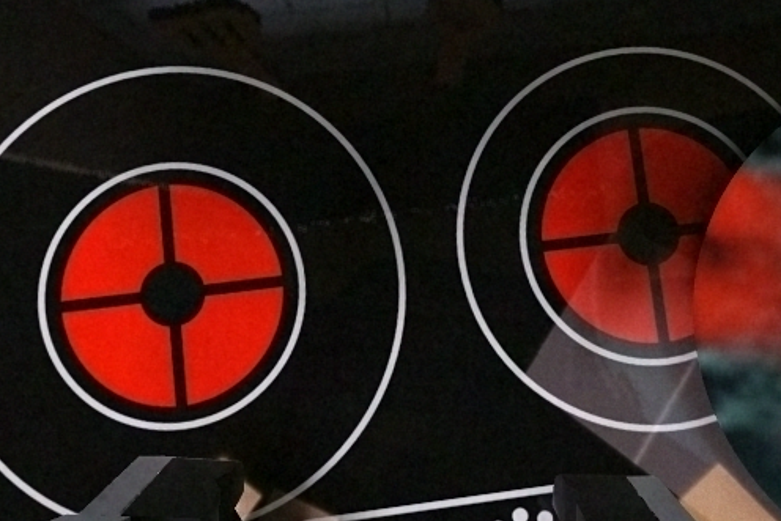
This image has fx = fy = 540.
<question>What is the two-direction offset between the gripper axis and pixel column 762, row 98? In millimeters, please.</question>
<answer>88 mm to the right and 72 mm up, roughly.</answer>
<question>What is the two-direction offset between the gripper axis and pixel column 348, row 95? In millimeters, please.</question>
<answer>13 mm to the left and 72 mm up, roughly.</answer>
<question>How far ahead along the tool axis is pixel column 348, row 95 from the TCP? In millimeters, please.</question>
<answer>About 47 mm along the axis.</answer>
<question>How far forward, along the gripper's axis, is pixel column 762, row 98 from the tips of the jaws? In millimeters, please.</question>
<answer>About 47 mm along the axis.</answer>
